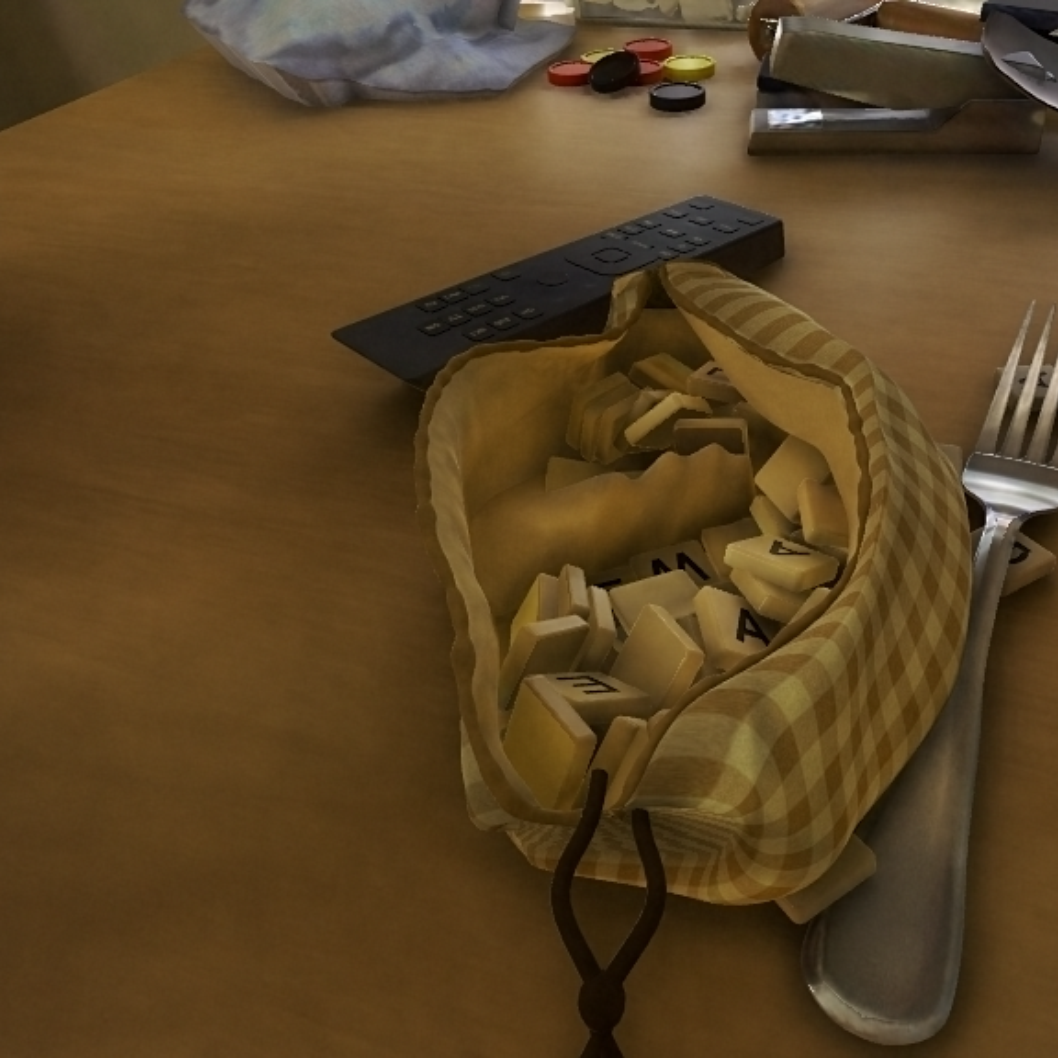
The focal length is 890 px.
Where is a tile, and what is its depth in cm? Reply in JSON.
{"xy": [607, 386], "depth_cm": 24.6}
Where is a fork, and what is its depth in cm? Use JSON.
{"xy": [849, 968], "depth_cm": 14.9}
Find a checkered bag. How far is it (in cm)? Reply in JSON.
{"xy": [787, 777], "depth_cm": 12.7}
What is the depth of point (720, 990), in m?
0.152
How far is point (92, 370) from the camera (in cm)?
31.5
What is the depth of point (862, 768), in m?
0.145
